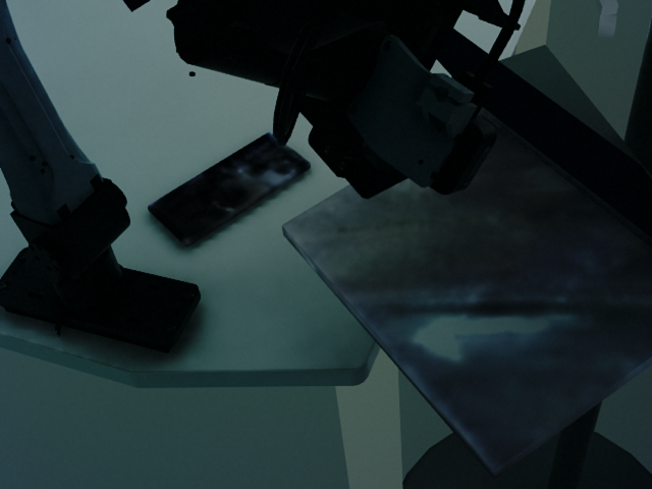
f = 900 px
- point [185, 168] observed depth (cm): 100.8
- point [494, 415] observed depth (cm): 62.8
- the black phone @ [241, 180] observed depth (cm): 97.3
- point [428, 257] observed depth (cm): 72.4
- point [368, 249] observed depth (cm): 74.0
